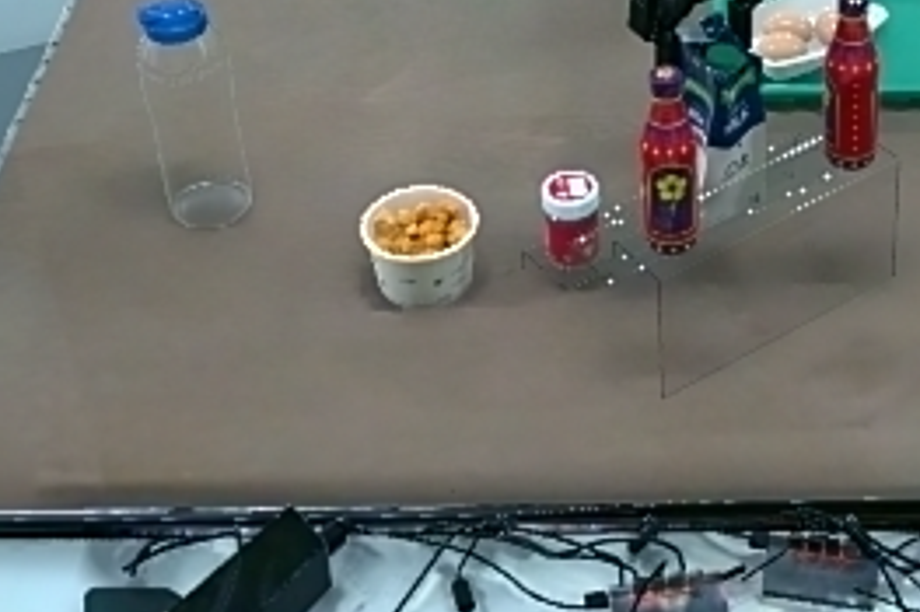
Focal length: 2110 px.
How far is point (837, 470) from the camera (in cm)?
188.7
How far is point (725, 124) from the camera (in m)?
1.944
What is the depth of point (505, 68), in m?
2.429
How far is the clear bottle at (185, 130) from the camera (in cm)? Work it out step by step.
Physical size ≈ 8.4 cm
Opposite edges: (154, 136), (237, 122)
Size in the image = √((237 − 154)² + (136 − 122)²) = 84 px
Depth = focal length × physical size / size in the image = 2110 × 8.4 / 84 = 211.0 cm
